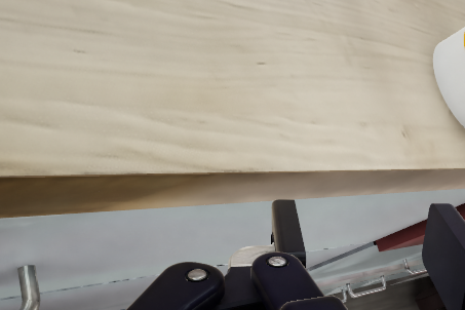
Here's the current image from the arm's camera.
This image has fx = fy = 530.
The gripper needs to line up with the surface at column 270, row 194; what side-to-side move does that take?
(A) right: 2.9 centimeters (B) left: 2.9 centimeters
B
Side of the surface at column 231, row 41 with respect to the end effector: left or right?
(A) left (B) right
A
hmm, the surface at column 88, row 3... left of my hand or right?
(A) left (B) right
A
